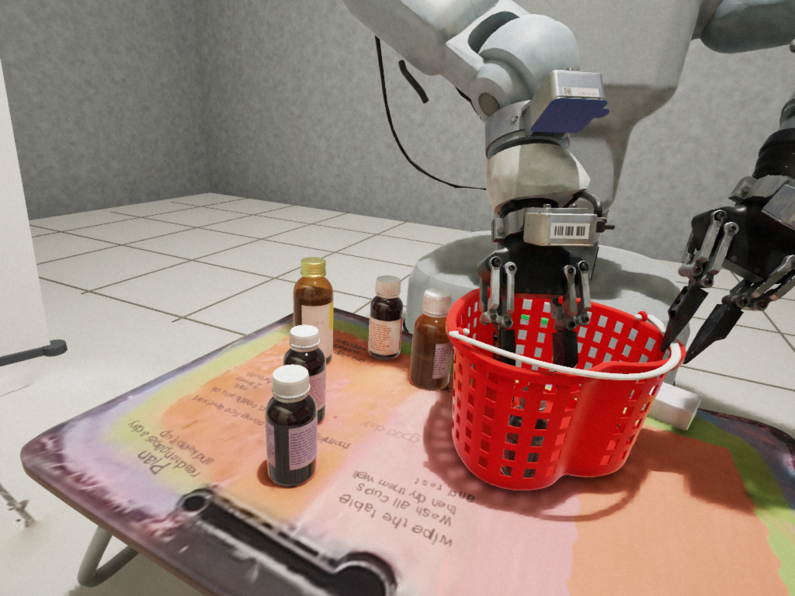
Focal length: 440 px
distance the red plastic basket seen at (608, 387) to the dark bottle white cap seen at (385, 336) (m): 0.283
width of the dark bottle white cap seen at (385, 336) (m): 0.043
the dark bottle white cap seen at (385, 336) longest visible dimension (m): 0.083
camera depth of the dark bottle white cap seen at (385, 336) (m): 0.569
